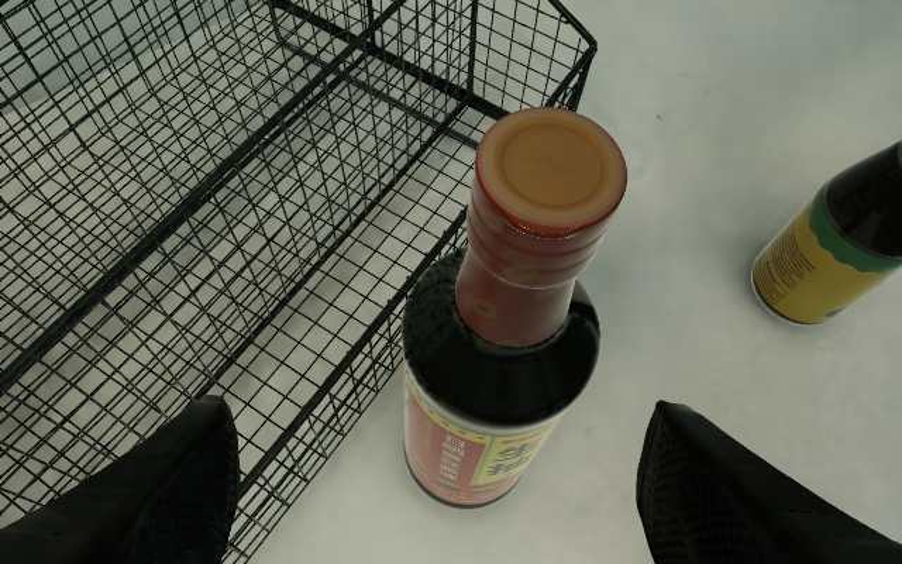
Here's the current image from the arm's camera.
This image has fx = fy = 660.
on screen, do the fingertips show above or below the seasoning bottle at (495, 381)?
below
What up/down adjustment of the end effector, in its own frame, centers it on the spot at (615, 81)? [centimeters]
up 2.7 cm
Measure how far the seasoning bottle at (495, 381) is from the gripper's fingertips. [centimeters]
6.9 cm
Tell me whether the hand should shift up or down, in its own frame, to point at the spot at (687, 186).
down
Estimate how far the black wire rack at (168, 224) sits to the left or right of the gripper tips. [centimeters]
left 9.2 cm
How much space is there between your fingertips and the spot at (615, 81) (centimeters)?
42.2 cm
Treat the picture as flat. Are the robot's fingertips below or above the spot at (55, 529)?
above
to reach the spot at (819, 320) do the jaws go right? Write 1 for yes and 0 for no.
1
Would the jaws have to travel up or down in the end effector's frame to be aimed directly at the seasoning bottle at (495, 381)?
down
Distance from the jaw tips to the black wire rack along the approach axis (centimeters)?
12.1 cm
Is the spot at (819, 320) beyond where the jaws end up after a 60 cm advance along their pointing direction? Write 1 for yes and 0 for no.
0
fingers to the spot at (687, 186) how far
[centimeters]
37.1 cm
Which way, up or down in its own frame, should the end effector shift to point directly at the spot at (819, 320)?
down
